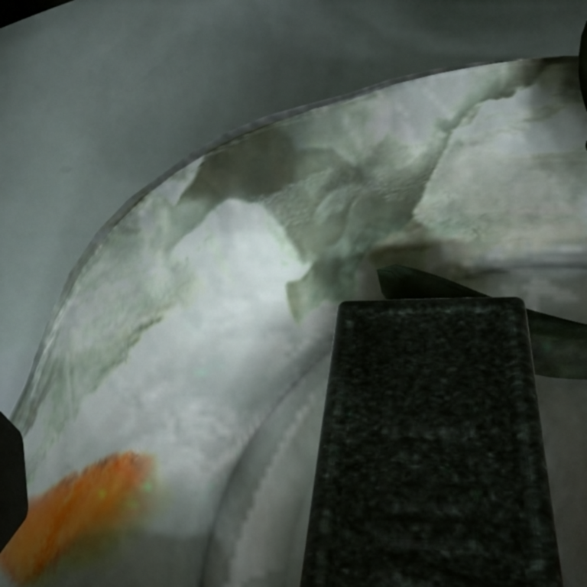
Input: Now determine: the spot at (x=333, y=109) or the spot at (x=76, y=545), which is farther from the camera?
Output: spot at (x=333, y=109)
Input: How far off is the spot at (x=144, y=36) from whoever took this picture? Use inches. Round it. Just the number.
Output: 17
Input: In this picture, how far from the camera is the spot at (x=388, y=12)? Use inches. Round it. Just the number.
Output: 16
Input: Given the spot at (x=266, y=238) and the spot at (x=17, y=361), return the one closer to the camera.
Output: spot at (x=266, y=238)
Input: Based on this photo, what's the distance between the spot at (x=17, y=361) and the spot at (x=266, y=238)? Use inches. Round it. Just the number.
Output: 5
